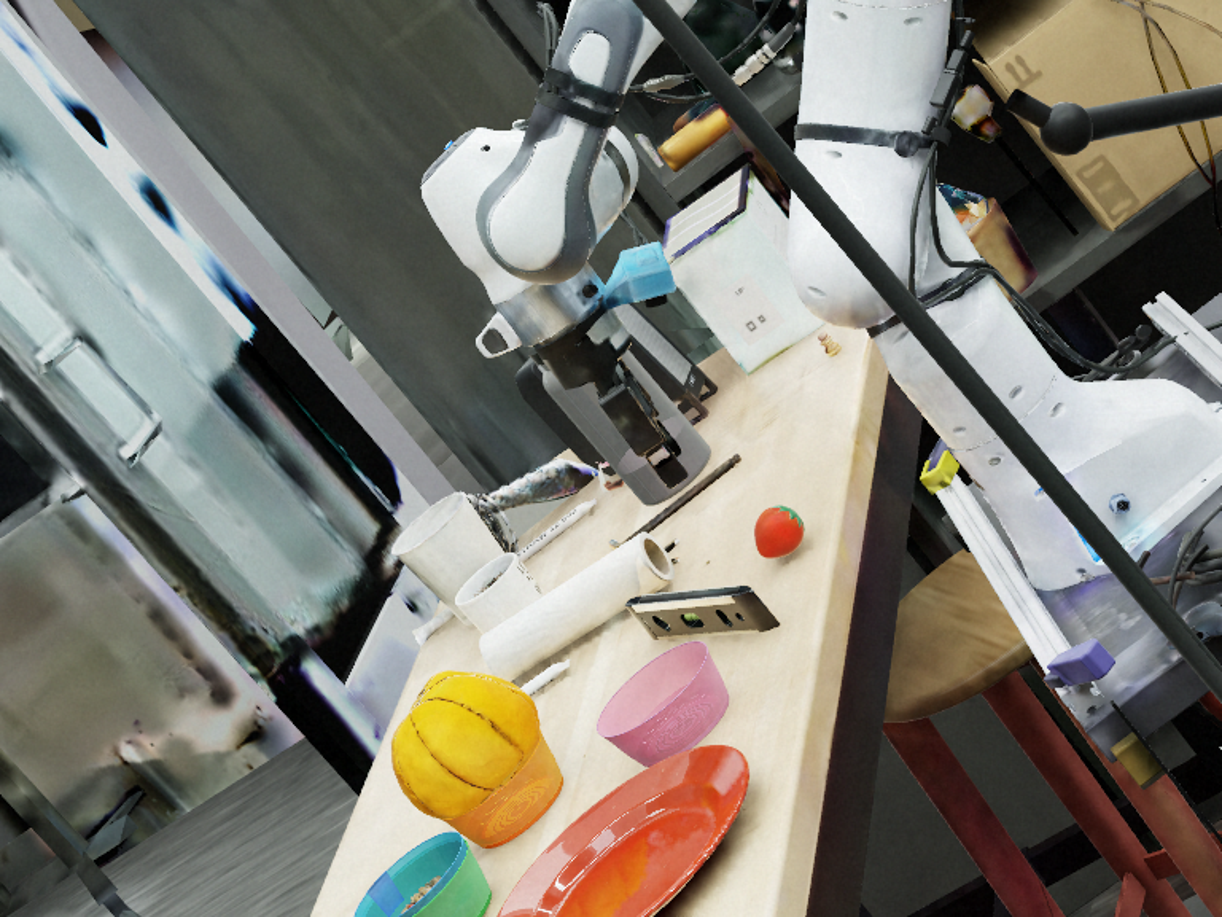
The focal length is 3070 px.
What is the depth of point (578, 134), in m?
2.44
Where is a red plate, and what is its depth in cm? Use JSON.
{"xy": [648, 831], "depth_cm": 248.0}
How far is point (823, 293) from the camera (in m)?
2.34
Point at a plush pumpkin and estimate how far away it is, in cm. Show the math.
Location: (470, 725)
Edge pixels: (418, 809), (505, 679)
Span in pixels = sqrt((505 - 418)^2 + (809 - 679)^2) = 156 px
True span ≈ 13.6 cm
Distance = focal length * true span / span in pixels = 3070 * 13.6 / 156 = 267.6 cm
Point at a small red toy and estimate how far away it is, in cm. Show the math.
Location: (783, 529)
Edge pixels: (779, 505), (779, 556)
Span in pixels = 556 - 505 = 51 px
True span ≈ 4.7 cm
Distance = focal length * true span / span in pixels = 3070 * 4.7 / 51 = 282.9 cm
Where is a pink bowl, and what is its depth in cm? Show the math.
Location: (646, 710)
Edge pixels: (623, 751), (714, 660)
Span in pixels = sqrt((714 - 623)^2 + (751 - 660)^2) = 129 px
True span ≈ 10.8 cm
Distance = focal length * true span / span in pixels = 3070 * 10.8 / 129 = 257.0 cm
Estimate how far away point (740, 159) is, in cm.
415.0
